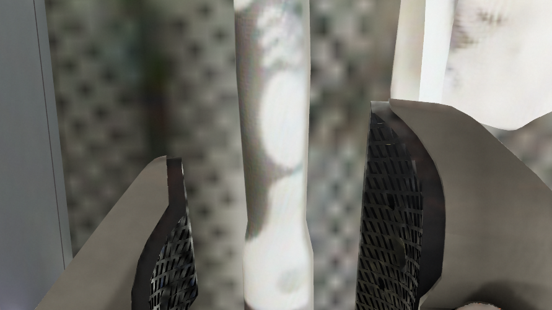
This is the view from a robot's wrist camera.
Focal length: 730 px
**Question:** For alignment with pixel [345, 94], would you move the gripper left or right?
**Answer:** right

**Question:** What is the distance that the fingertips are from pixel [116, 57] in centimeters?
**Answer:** 4.2

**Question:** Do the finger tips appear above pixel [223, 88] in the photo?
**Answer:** no

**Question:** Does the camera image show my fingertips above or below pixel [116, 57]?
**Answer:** below

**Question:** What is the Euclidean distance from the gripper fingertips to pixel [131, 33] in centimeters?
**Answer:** 4.2

